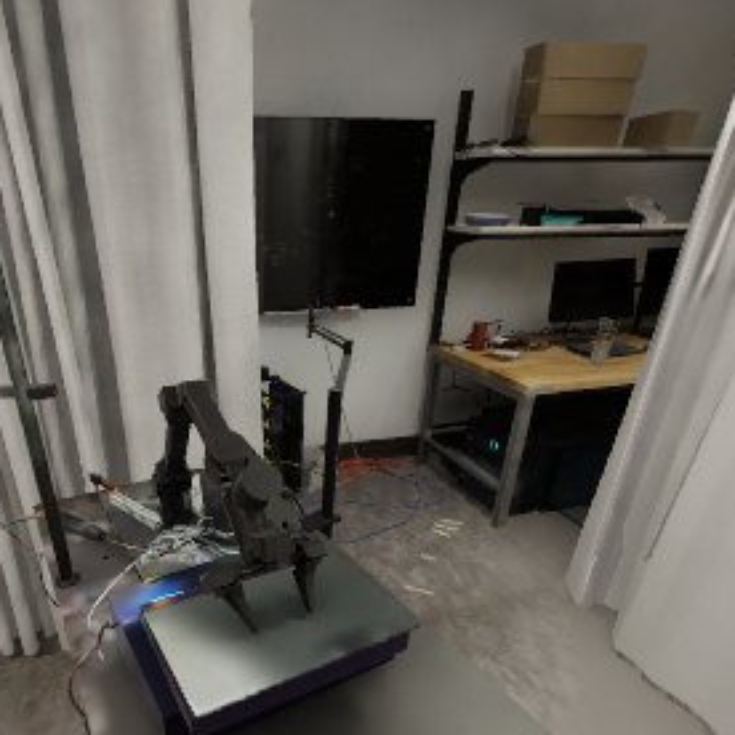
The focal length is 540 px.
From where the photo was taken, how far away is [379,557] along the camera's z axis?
2.533 m

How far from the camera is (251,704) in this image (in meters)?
0.579

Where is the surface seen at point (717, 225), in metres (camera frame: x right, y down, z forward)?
(0.980, -0.327, 2.057)

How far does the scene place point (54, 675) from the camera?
5.079 ft

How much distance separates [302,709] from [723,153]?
76.30 inches

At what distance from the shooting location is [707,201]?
200.6 cm

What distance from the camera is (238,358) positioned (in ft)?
6.154

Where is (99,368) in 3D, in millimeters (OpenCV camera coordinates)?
(-993, 47, 1819)

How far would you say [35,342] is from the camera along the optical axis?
5.028ft

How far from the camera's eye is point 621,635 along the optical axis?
2.073 meters

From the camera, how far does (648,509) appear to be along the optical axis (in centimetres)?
223.8

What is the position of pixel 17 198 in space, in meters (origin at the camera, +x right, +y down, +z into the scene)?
(-1.001, -0.424, 1.480)

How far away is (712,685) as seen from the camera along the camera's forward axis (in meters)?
1.800

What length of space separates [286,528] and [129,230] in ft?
4.245
